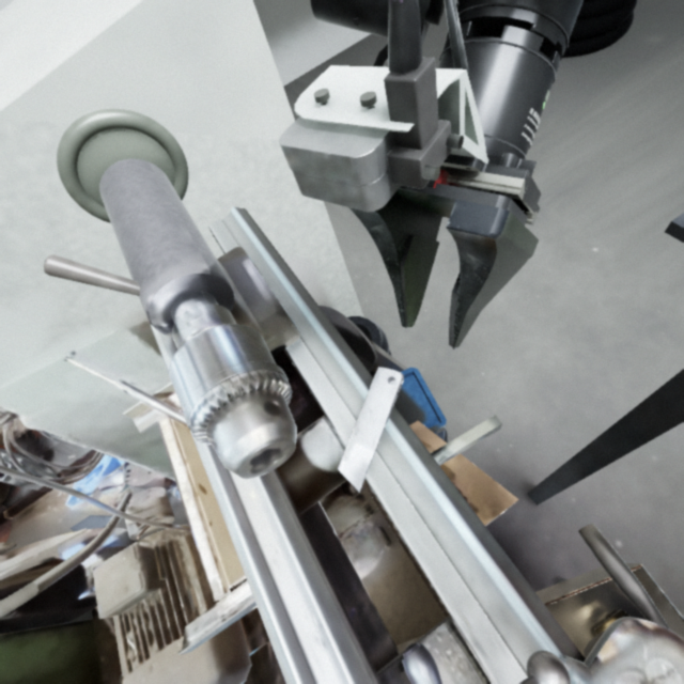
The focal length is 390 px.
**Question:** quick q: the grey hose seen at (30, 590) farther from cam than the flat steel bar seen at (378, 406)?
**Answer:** yes

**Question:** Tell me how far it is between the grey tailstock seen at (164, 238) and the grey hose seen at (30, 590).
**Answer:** ~21.9 in

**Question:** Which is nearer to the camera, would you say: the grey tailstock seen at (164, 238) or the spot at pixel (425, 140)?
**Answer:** the spot at pixel (425, 140)

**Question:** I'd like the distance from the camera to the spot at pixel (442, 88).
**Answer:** ~4.9 in

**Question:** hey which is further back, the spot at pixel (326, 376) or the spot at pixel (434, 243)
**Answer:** the spot at pixel (326, 376)

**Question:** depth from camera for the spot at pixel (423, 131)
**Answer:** ~4.8 in

